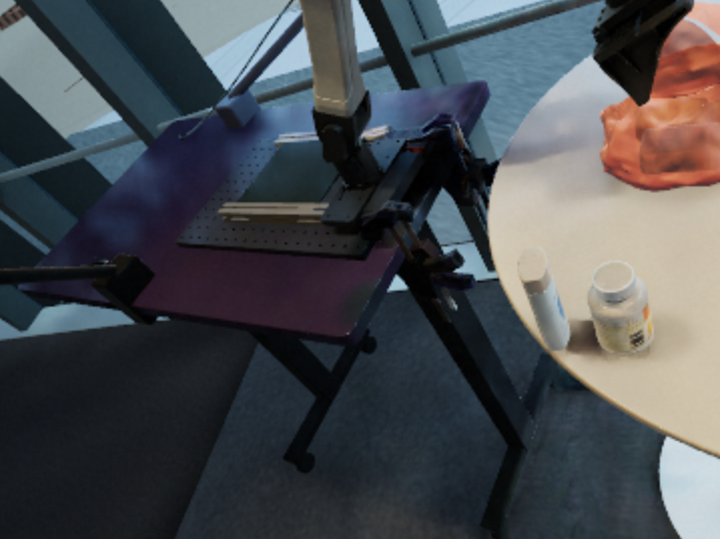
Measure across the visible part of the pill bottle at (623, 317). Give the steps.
Actual size: about 5.3 cm
Edges: (593, 325), (649, 312)
Size in pixels = sqrt((649 - 593)^2 + (325 - 312)^2) = 57 px
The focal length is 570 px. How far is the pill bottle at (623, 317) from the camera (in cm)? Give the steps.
Distance = focal length * actual size / size in pixels = 570 * 5.3 / 57 = 53.0 cm
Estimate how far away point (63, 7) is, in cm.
170.6
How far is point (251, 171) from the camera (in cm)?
114.8
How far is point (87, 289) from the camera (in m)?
1.124
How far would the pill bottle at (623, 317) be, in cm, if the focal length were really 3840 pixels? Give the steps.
Distance = focal length * actual size / size in pixels = 3840 * 5.3 / 57 = 357.1 cm
